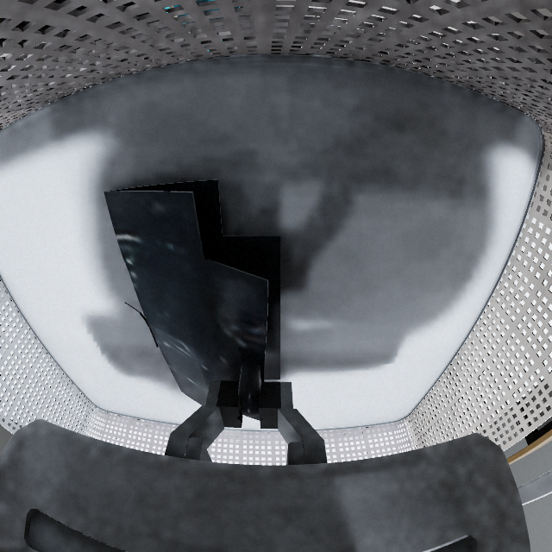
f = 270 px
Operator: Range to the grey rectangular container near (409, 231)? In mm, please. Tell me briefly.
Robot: It's 110 mm away.
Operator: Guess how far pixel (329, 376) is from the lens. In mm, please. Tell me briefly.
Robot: It's roughly 175 mm from the lens.
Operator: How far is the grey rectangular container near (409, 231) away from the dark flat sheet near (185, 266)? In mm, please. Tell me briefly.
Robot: Looks like 97 mm.
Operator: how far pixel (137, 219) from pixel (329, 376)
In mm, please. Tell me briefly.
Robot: approx 153 mm
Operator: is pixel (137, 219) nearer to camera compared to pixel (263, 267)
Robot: Yes.
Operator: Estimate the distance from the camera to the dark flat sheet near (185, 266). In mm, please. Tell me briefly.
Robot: I'd estimate 101 mm.
